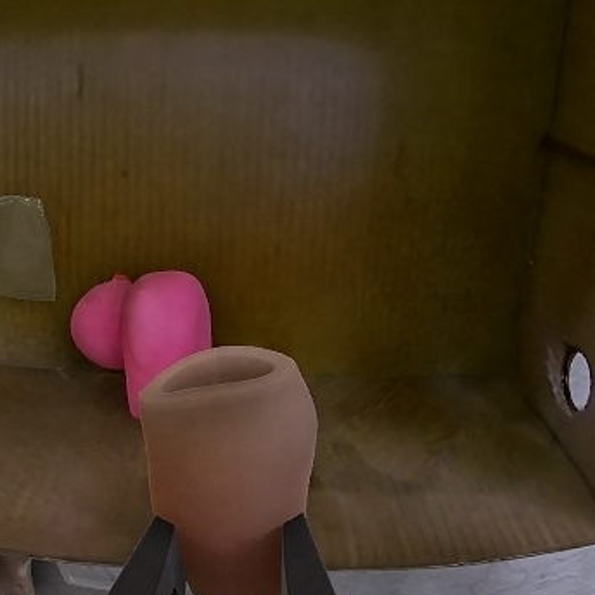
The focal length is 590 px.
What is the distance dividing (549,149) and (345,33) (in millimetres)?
85

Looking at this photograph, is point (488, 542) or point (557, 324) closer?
point (488, 542)

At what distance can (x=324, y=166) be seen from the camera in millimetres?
198

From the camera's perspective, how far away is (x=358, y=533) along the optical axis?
14.8 centimetres

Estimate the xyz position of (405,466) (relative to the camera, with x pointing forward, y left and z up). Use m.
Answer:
(0.175, -0.033, -0.052)

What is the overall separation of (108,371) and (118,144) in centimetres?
8.4

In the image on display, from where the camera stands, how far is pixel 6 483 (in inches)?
5.91

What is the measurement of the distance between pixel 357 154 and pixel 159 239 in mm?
74

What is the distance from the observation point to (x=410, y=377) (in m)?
0.223

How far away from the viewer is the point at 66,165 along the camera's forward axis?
0.624 feet

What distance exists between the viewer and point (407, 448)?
0.600 ft

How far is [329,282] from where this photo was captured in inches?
8.32

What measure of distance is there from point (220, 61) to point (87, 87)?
0.152ft

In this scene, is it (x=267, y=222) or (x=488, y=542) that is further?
(x=267, y=222)

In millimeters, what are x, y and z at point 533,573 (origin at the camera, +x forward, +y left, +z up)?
(208, -96, -111)

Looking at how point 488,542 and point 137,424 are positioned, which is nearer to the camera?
point 488,542

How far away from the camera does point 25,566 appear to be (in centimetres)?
19.8
